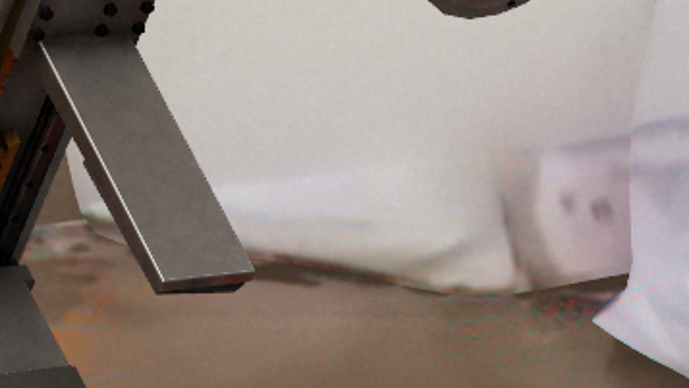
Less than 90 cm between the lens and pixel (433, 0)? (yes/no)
no

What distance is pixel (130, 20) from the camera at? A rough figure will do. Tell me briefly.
About 105 cm.

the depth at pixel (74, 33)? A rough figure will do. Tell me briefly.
Roughly 104 cm from the viewpoint.

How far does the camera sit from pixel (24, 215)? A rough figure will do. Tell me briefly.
Maybe 111 cm.

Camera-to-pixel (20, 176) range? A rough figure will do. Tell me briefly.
Approximately 110 cm.

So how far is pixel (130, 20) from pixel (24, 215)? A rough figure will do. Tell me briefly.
Roughly 9 cm in a straight line.

